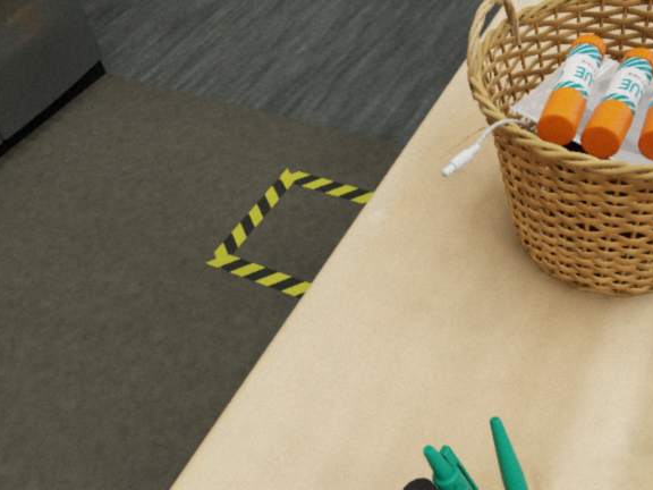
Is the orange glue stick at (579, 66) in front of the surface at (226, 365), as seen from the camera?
Yes
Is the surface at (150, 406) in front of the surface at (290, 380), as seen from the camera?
No
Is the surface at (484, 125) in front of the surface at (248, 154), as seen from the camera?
Yes
